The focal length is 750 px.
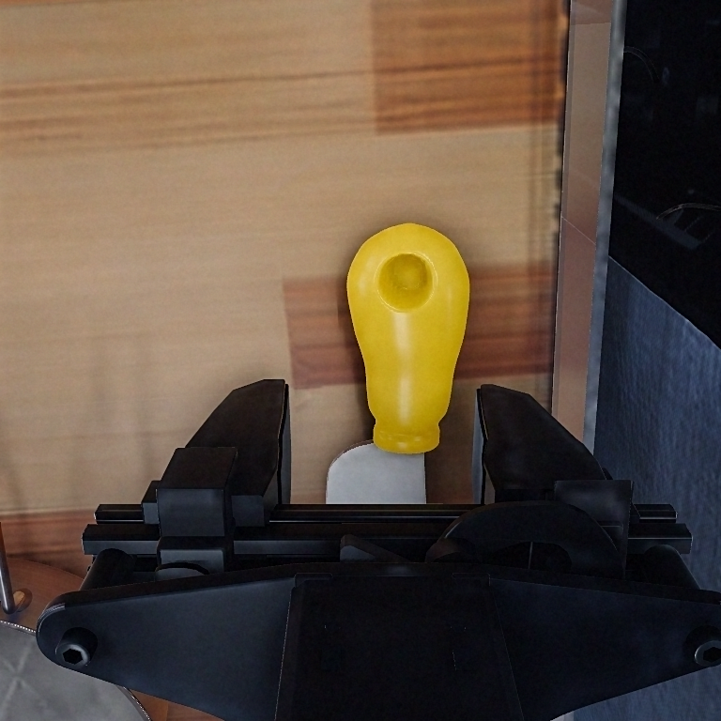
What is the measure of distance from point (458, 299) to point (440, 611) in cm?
7.8

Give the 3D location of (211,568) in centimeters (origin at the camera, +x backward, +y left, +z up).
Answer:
(-11.9, 2.3, -3.3)

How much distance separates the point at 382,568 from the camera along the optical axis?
10.7cm

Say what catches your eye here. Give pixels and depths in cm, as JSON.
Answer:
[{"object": "knife", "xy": [416, 372], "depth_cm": 16.8}]

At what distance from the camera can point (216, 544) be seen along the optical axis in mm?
118

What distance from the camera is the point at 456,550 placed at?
110 mm

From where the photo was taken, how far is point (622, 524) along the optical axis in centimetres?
12.1

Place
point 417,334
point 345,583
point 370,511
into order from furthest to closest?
point 417,334 → point 370,511 → point 345,583

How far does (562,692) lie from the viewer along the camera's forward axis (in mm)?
113

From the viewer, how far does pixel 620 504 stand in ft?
0.394

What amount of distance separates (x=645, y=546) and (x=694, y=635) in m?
0.018

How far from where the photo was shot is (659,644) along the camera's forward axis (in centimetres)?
11.0

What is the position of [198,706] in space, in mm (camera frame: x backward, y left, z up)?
(-114, 25, -52)

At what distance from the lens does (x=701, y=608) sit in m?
0.107

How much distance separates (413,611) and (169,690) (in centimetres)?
4.2

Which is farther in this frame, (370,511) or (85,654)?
(370,511)

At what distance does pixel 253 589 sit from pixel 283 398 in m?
0.056
